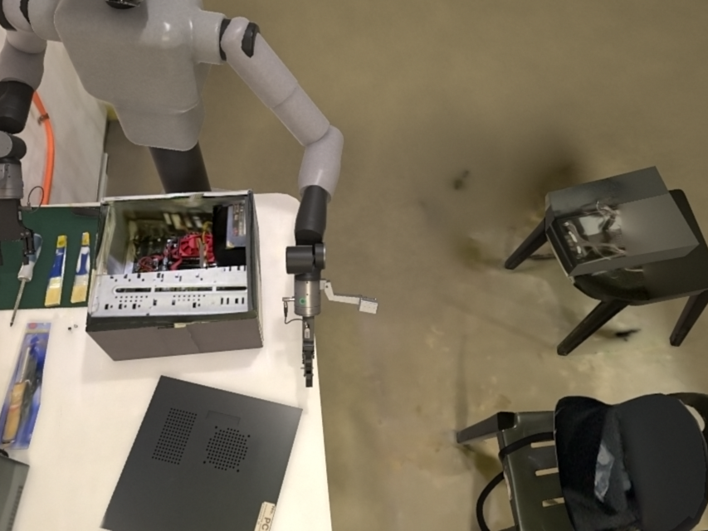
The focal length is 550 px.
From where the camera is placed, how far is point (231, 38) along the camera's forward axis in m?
1.108

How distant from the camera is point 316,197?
47.13 inches

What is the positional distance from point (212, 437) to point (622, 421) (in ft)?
3.408

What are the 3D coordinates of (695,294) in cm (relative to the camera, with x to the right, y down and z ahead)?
(123.5, 10.7, 195.1)

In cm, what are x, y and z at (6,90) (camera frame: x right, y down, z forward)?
(-80.8, -40.8, 130.4)

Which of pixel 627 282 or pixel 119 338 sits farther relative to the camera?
pixel 627 282

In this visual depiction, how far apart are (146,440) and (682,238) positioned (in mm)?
1783

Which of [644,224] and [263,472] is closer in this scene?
[263,472]

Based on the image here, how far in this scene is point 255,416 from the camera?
1222 mm

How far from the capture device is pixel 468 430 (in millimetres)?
1850

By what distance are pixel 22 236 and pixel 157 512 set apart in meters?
0.685

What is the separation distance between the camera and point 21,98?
130.5 cm

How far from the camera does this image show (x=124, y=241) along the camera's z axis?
1.423 metres

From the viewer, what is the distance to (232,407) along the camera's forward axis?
1.227 metres

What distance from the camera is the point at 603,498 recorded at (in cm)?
139.5

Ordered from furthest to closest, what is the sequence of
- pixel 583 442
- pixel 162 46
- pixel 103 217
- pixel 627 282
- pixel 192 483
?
1. pixel 627 282
2. pixel 583 442
3. pixel 103 217
4. pixel 192 483
5. pixel 162 46

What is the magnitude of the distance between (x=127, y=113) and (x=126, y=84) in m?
0.119
